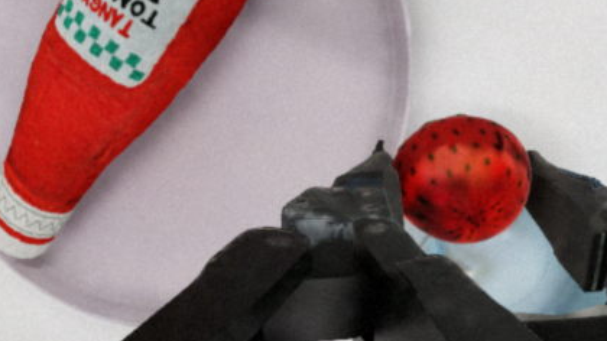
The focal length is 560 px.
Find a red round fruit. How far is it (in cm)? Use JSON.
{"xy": [486, 165], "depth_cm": 15.8}
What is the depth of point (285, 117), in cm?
27.6
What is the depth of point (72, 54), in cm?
20.6
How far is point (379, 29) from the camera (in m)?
0.268
